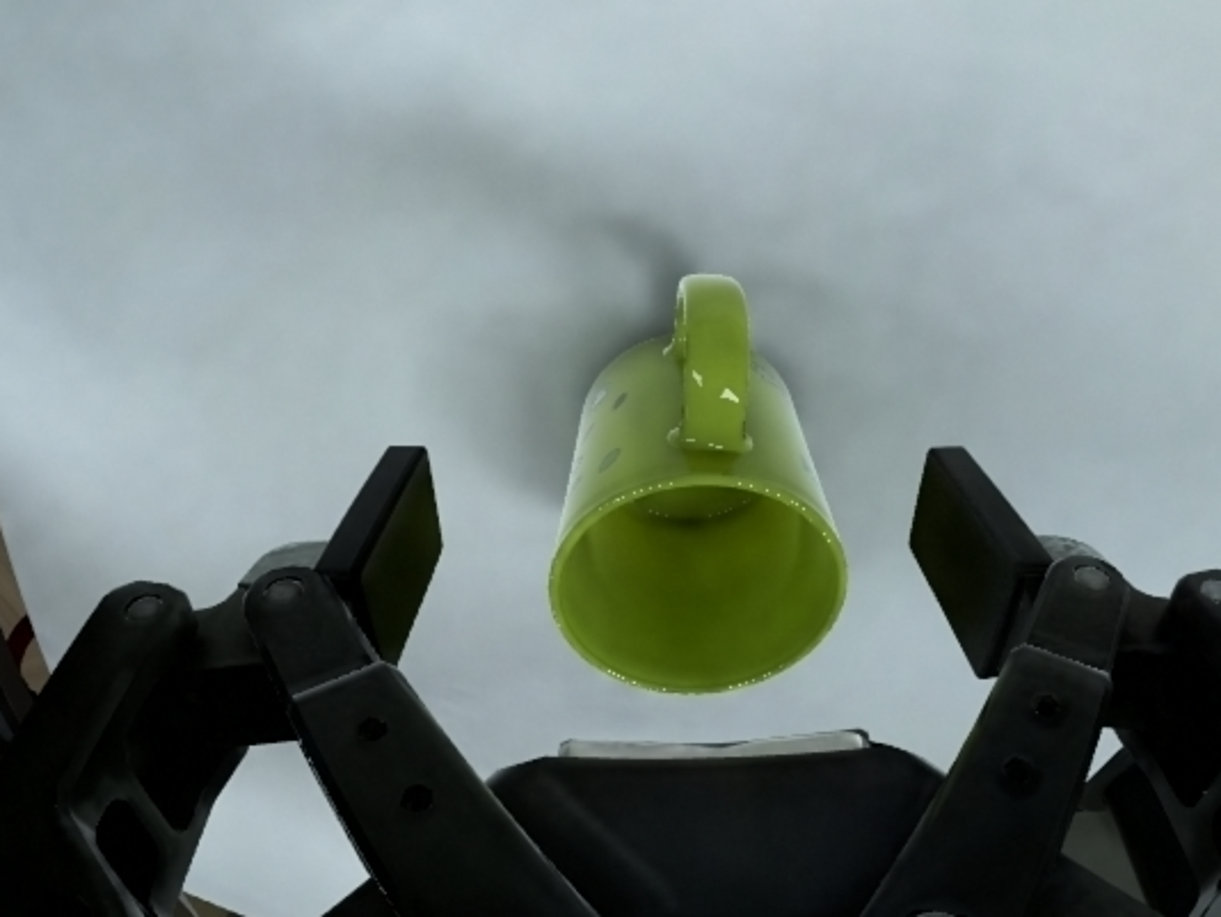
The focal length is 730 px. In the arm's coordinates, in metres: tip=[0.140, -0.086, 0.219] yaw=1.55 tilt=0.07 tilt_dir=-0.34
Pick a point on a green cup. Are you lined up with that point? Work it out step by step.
Green cup: pixel (753, 543)
Where the gripper would land: (670, 254)
Error right in the picture ≈ 0.032 m
Error up in the picture ≈ -0.098 m
Picture right, in the arm's axes = (cos(yaw), sin(yaw)) = (cos(1.55), sin(1.55)) = (0.021, 1.000)
Picture up, in the arm's axes = (-sin(yaw), cos(yaw)) = (-1.000, 0.021)
Move = error right × picture right + error up × picture up = 0.032 × (0.021, 1.000) + (-0.098) × (-1.000, 0.021) = (0.099, 0.030) m
Goal = tip + move = (0.140, -0.086) + (0.099, 0.030) = (0.239, -0.056) m
Distance to move = √(0.099² + 0.030²) = 0.103 m
Lined up (within 0.02 m)? 0.103 ≥ 0.02, so no
